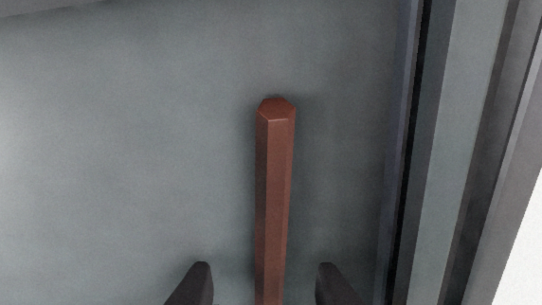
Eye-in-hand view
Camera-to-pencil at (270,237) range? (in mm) 121mm
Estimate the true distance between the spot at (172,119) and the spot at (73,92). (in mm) 18mm
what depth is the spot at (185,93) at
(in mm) 100mm
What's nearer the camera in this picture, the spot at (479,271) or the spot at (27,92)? the spot at (27,92)
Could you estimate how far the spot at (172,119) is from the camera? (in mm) 104mm
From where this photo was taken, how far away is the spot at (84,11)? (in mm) 86mm
